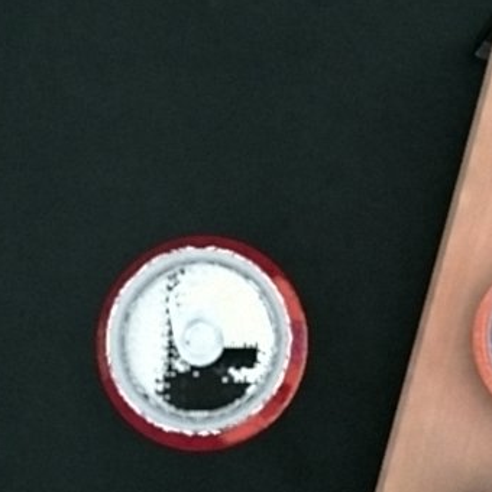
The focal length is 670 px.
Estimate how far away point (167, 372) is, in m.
0.196
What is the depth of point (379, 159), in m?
0.338
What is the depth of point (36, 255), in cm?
32.3
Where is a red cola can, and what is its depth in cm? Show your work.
Position in the image: (184, 306)
Edges: (201, 237), (201, 449)
Size in the image = 449 - 237 = 212 px
Real size ≈ 6.3 cm
Depth = focal length · real size / size in the image = 670 · 6.3 / 212 = 19.9 cm
